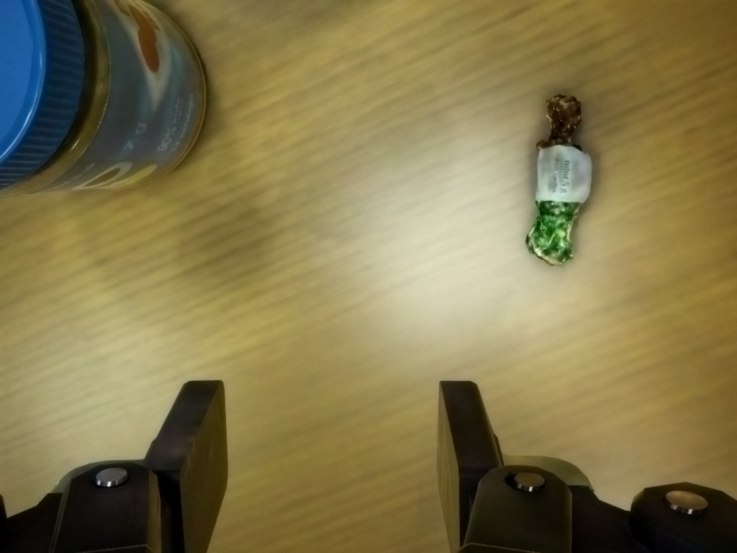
**Question:** Estimate the camera's range to the point at (x=604, y=217).
**Answer:** 306 millimetres

**Question:** camera to the point at (x=508, y=155) distance pls
**Answer:** 306 millimetres

**Question:** Out of the point at (x=581, y=283) and the point at (x=569, y=468), which one is the farther away?
**Answer:** the point at (x=581, y=283)

**Question:** How far apart, point to point, are the point at (x=569, y=468) and the point at (x=581, y=283)?
**Answer:** 205 millimetres

**Question:** the depth at the point at (x=62, y=153)?
**Answer:** 216 millimetres

**Question:** What distance is the point at (x=407, y=348) from the camera at?
**Answer:** 320 millimetres

**Question:** distance from camera to the point at (x=206, y=176)?
**Answer:** 316 millimetres

